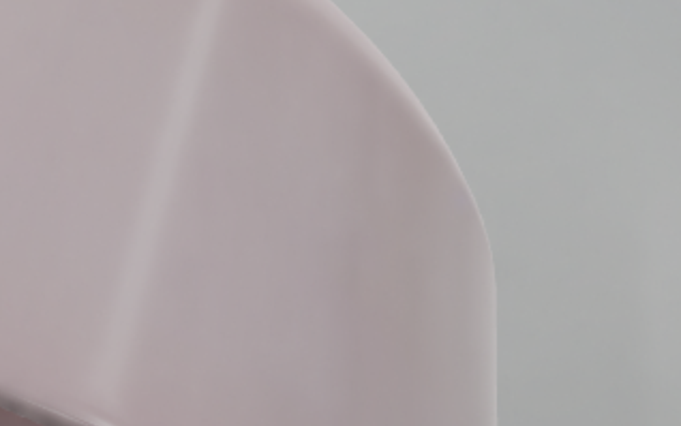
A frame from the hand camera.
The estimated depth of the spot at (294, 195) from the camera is 11.7 cm.
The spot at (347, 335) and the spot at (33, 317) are 2.4 cm apart.
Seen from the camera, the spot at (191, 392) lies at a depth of 10.4 cm.
